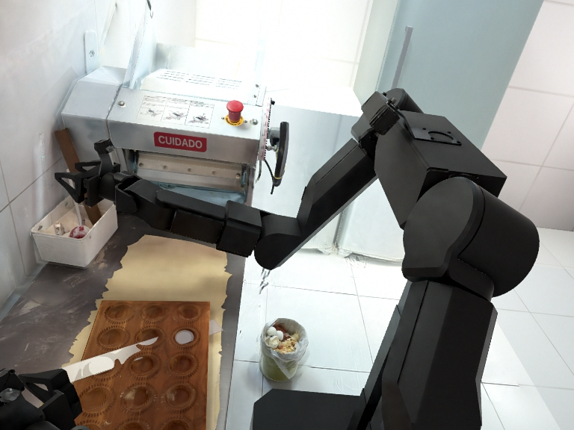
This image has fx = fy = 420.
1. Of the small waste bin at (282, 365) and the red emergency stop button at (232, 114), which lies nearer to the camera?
the red emergency stop button
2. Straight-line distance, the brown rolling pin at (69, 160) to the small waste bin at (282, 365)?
1142 mm
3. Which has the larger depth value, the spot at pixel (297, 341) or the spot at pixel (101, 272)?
the spot at pixel (297, 341)
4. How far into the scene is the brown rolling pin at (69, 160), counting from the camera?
995 mm
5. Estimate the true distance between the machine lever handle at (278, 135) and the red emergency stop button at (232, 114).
130 mm
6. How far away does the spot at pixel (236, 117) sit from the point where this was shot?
1006 mm
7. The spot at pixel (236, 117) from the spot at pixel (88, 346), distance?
589 mm
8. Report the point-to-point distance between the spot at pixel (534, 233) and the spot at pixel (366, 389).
736 mm
